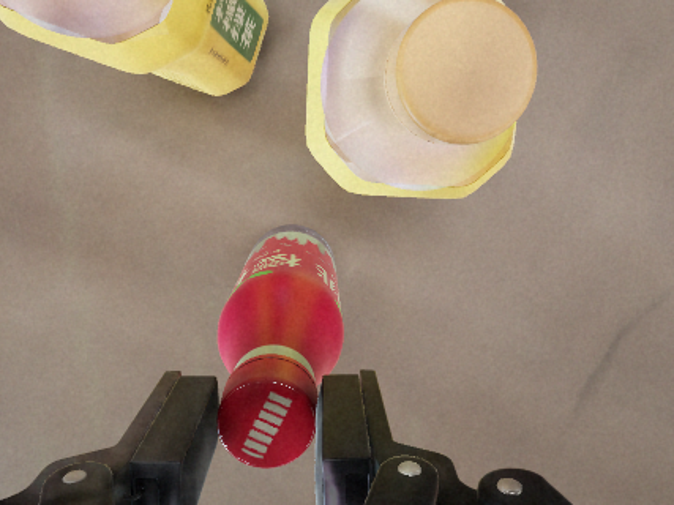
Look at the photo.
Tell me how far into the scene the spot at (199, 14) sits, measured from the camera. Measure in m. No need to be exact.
0.16 metres
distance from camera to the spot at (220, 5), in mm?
197 millimetres
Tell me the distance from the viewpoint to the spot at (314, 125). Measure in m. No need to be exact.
0.17 metres
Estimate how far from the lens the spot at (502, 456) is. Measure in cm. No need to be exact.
38 centimetres
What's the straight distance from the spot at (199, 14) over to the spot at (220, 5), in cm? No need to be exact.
4 centimetres
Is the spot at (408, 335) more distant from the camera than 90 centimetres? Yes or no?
No
